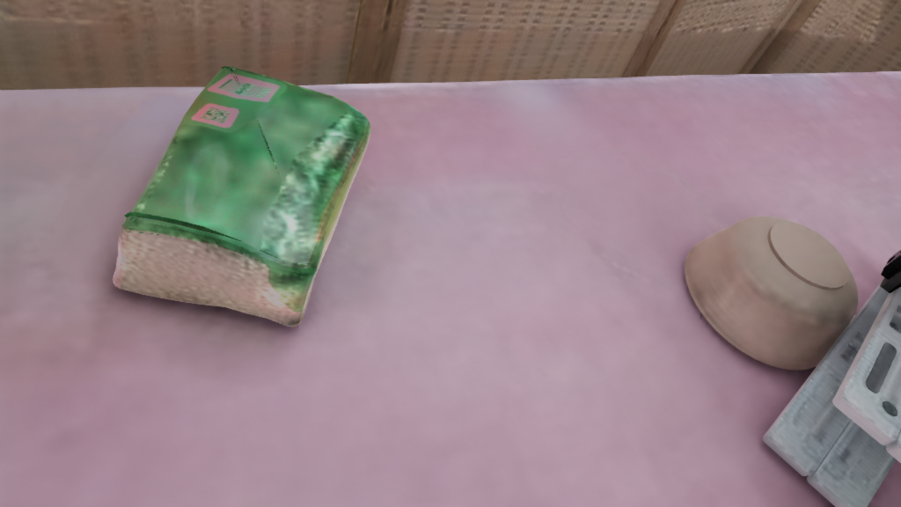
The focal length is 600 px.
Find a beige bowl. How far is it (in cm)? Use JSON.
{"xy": [751, 261], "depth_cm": 38.8}
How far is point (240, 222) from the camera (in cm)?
28.3
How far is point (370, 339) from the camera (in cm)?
33.1
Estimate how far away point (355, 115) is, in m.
0.358
